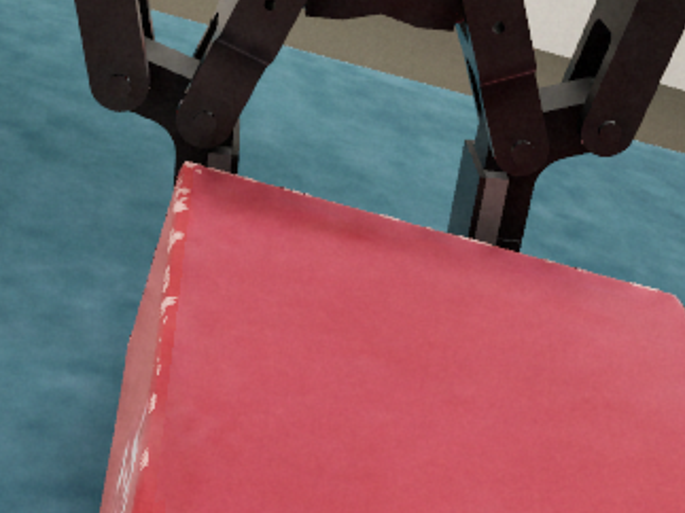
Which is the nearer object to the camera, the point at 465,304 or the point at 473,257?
the point at 465,304

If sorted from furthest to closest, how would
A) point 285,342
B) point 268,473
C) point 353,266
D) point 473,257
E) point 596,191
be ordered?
point 596,191 > point 473,257 > point 353,266 > point 285,342 > point 268,473

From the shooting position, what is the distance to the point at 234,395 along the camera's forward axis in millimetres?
196

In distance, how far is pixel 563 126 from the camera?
281 millimetres

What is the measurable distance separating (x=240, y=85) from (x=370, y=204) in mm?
148

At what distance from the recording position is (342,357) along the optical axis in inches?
8.53

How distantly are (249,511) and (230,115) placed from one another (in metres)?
0.116

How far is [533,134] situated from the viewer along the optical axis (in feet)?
0.905

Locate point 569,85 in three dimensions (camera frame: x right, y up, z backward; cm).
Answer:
(5.1, 3.8, -28.9)

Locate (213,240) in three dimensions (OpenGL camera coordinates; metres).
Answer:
(-0.024, 0.003, -0.239)

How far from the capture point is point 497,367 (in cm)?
23.1

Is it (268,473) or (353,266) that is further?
(353,266)

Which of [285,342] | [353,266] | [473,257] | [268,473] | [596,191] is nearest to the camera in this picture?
[268,473]

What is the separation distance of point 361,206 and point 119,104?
15.0 centimetres

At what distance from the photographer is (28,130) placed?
378 millimetres

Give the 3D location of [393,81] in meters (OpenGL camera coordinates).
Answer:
(0.021, 0.072, -0.530)

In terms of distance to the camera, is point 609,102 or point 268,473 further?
point 609,102

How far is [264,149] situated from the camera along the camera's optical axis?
42.2cm

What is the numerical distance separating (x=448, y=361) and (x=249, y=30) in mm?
79

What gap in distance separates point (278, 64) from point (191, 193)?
257mm

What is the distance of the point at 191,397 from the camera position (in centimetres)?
19.2

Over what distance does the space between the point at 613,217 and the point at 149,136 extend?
0.176 meters

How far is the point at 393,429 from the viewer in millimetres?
202
